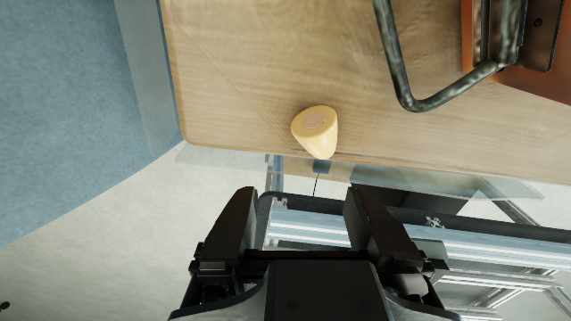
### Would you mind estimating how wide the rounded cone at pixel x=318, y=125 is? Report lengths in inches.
That'd be about 1.3 in.

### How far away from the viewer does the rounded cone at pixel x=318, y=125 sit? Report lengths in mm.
I'd estimate 158 mm.

